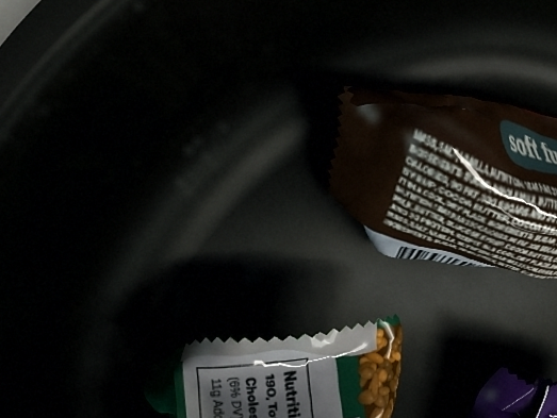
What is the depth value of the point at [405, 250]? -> around 9.1 centimeters
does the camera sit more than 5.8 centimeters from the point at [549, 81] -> yep
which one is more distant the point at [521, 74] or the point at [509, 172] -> the point at [521, 74]
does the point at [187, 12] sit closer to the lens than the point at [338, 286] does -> yep
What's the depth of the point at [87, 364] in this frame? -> around 9.7 centimeters
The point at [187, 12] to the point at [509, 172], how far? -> around 5.8 centimeters
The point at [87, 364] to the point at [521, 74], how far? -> around 13.3 centimeters
